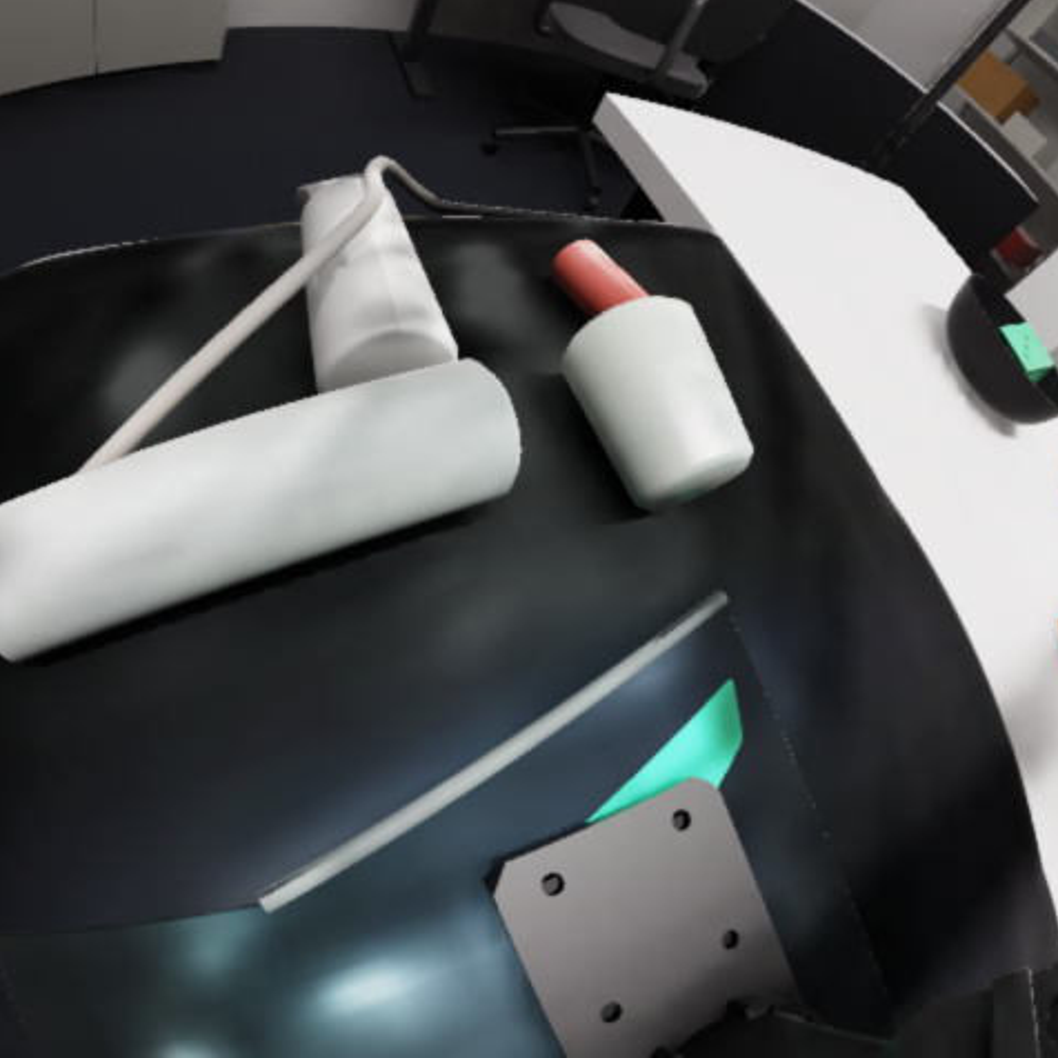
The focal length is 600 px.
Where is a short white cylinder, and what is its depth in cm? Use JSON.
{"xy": [625, 358], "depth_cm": 17.3}
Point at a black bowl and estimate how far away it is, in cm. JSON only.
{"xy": [983, 358], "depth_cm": 44.6}
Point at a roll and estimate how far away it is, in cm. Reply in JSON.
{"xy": [98, 550], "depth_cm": 9.6}
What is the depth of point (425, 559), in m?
0.16
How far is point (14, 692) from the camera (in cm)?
9.9
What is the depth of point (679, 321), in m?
0.18
